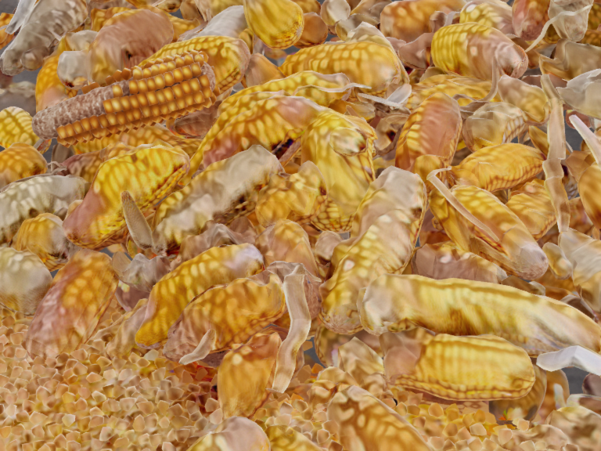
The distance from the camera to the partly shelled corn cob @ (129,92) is 111.3 cm.
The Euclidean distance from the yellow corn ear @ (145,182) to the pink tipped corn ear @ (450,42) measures 23.2 cm.
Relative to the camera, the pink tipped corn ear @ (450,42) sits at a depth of 115.3 cm.
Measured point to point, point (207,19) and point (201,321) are 31.2 cm apart.
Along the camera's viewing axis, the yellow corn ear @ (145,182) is 103.7 cm out.
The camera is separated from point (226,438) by 88.9 cm.
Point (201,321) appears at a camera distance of 96.0 cm.
